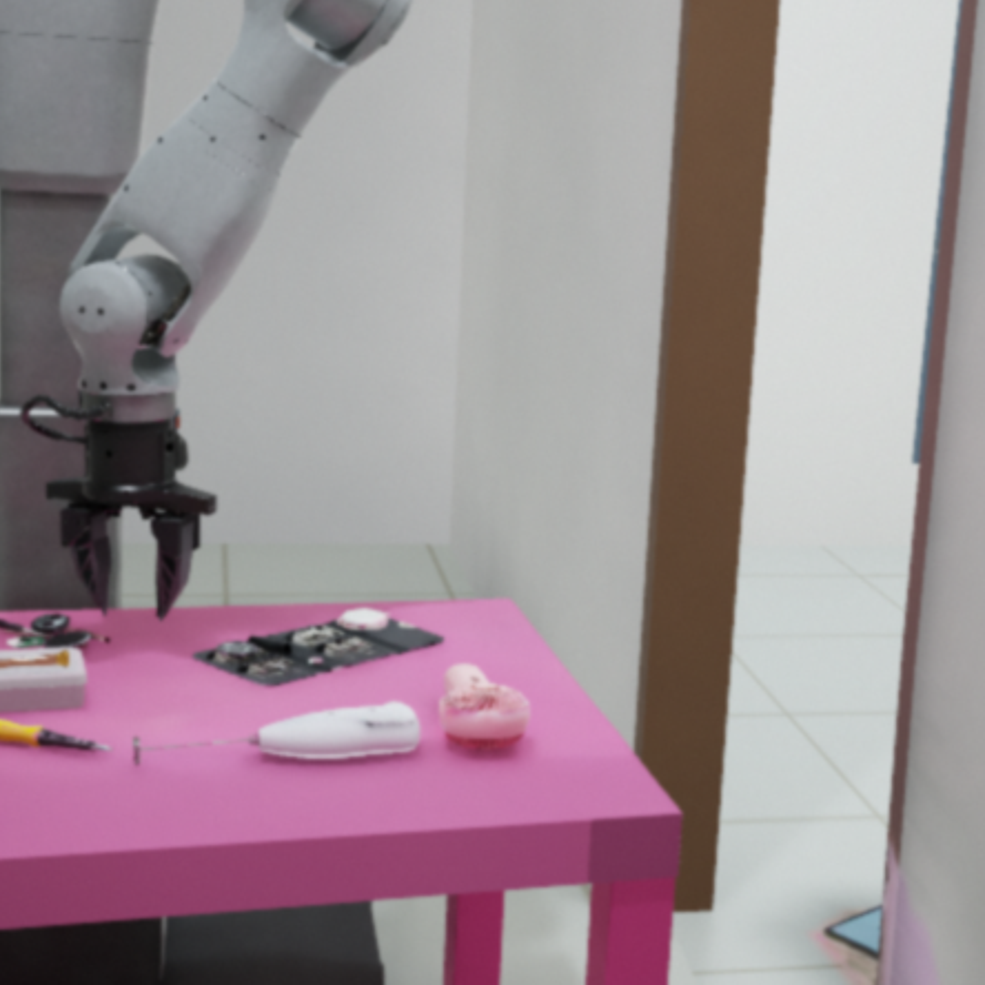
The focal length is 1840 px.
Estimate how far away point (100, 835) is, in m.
1.201
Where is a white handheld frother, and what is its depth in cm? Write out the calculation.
Pixel: (331, 730)
Opposite edges: (248, 741), (419, 724)
Span in the image = √((419 − 248)² + (741 − 724)²) = 172 px
Physical span ≈ 12.5 cm
Depth = focal length × physical span ÷ span in the image = 1840 × 12.5 ÷ 172 = 133.7 cm
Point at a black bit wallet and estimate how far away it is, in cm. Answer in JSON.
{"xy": [402, 637], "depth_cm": 165.1}
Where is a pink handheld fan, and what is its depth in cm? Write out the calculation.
Pixel: (475, 697)
Opposite edges: (439, 701), (529, 716)
Span in the image = √((529 − 439)² + (716 − 701)²) = 91 px
Physical span ≈ 6.9 cm
Depth = focal length × physical span ÷ span in the image = 1840 × 6.9 ÷ 91 = 139.5 cm
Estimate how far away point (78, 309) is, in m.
1.466
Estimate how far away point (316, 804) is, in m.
1.274
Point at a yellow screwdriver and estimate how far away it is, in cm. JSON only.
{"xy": [16, 733], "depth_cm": 134.3}
